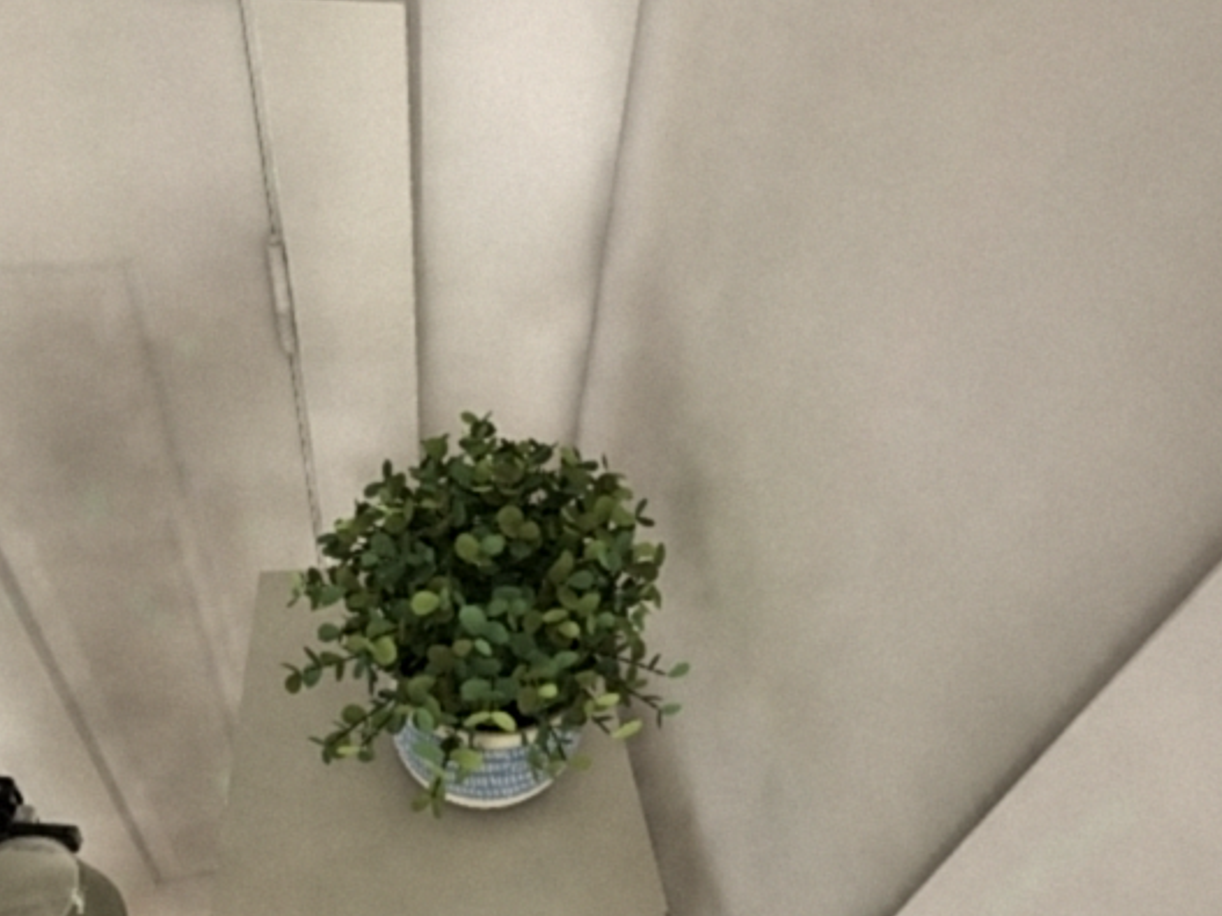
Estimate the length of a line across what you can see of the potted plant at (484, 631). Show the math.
Actual size ≈ 21.7 cm
Endpoints: (385, 459), (563, 767)
Apparent size = √((563 − 385)² + (767 − 459)²) = 356 px
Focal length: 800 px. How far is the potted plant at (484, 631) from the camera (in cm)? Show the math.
Depth = focal length × actual size ÷ apparent size = 800 × 21.7 ÷ 356 = 48.8 cm
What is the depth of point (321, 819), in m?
0.579
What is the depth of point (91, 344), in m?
0.735
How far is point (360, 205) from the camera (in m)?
0.681
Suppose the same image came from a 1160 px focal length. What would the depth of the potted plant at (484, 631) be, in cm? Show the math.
Depth = focal length × actual size ÷ apparent size = 1160 × 21.7 ÷ 356 = 70.7 cm
